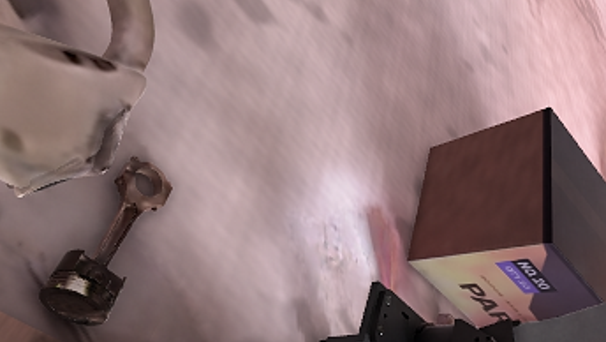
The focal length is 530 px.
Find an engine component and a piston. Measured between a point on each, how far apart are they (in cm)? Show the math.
Engine component: at (41, 126), depth: about 44.4 cm
Piston: at (90, 291), depth: about 52.0 cm
Offset across the image: about 16.5 cm
Depth offset = 52.0 - 44.4 = 7.6 cm
Straight-line distance = sqrt(offset across the image^2 + depth offset^2) = sqrt(16.5^2 + 7.6^2) = 18.2 cm
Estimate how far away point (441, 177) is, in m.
1.117
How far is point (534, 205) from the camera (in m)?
0.901
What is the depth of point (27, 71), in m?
0.443
